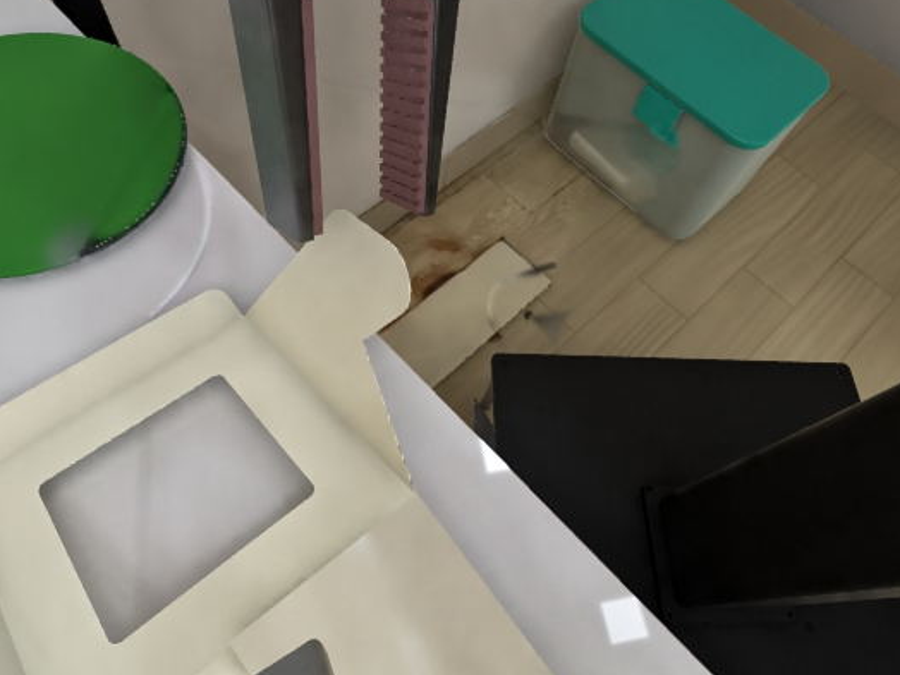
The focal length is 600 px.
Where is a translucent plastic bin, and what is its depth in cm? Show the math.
Location: (627, 110)
Edges: (553, 105), (750, 178)
Size in pixels = √((750 − 553)² + (178 − 105)²) = 210 px
Physical size ≈ 47.3 cm
Depth = focal length × physical size / size in pixels = 600 × 47.3 / 210 = 135.1 cm
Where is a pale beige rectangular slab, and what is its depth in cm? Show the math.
Location: (500, 268)
Edges: (445, 286), (490, 338)
Size in pixels = √((490 − 445)² + (338 − 286)²) = 69 px
Physical size ≈ 15.2 cm
Depth = focal length × physical size / size in pixels = 600 × 15.2 / 69 = 132.2 cm
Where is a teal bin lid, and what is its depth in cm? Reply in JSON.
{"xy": [775, 79], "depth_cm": 120.5}
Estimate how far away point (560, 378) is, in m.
0.871
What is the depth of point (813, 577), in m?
0.512
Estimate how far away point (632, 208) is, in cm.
143.3
